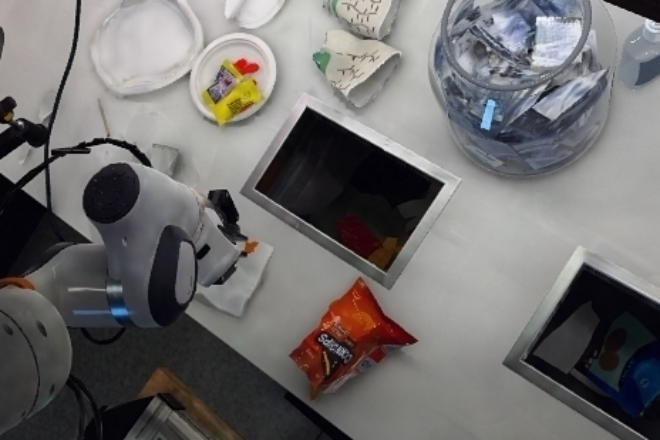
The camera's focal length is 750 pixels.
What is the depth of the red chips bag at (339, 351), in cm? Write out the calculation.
Physical span ≈ 13.5 cm
Opposite edges: (309, 380), (383, 313)
Span in the image = √((383 - 309)² + (380 - 313)²) = 100 px
Distance = focal length × physical span / span in the image = 750 × 13.5 / 100 = 101.2 cm
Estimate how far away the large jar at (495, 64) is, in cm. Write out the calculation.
Physical span ≈ 23.3 cm
Opposite edges: (432, 39), (608, 110)
Span in the image = √((608 - 432)² + (110 - 39)²) = 190 px
Distance = focal length × physical span / span in the image = 750 × 23.3 / 190 = 92.0 cm
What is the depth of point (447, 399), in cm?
102.0
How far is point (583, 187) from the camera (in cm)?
101.0
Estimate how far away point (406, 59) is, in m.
1.134
